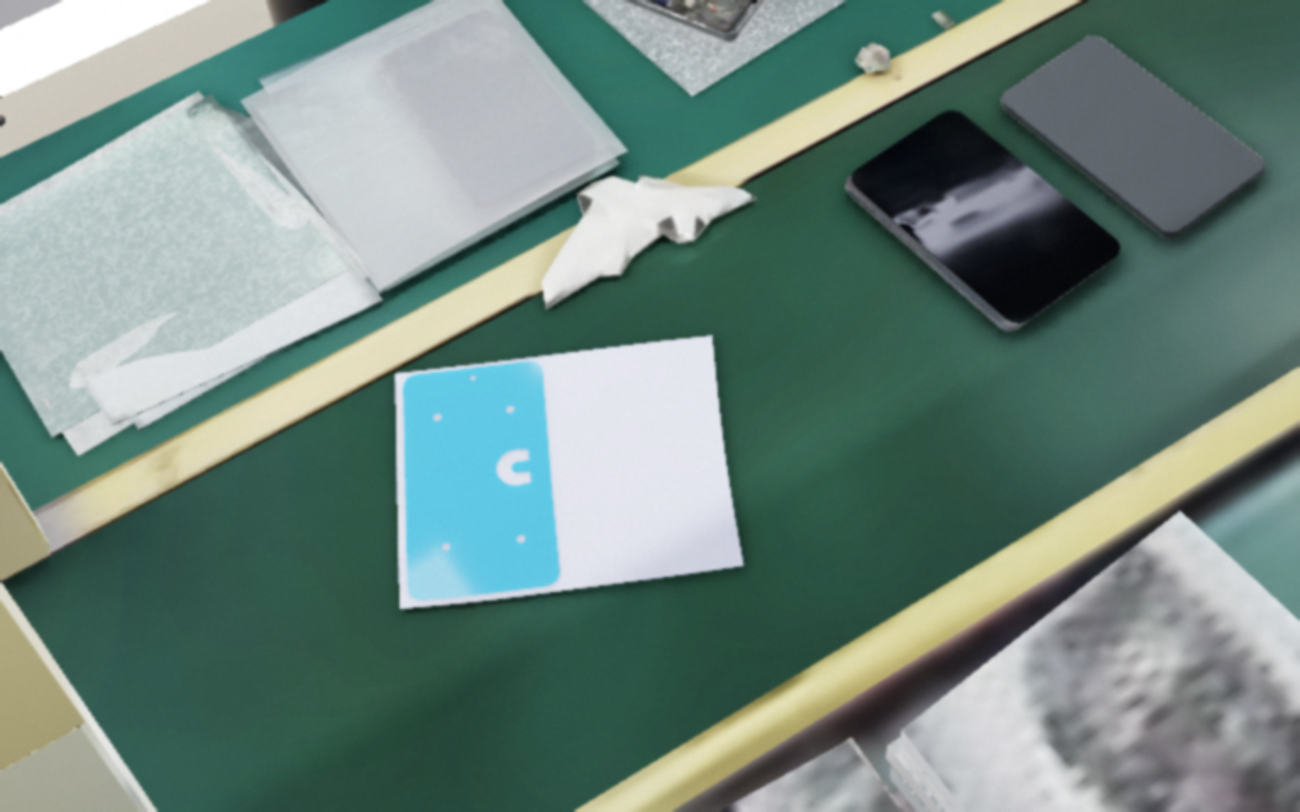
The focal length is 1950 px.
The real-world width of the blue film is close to 0.1 m.
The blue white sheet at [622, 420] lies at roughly 1.5 m from the camera.
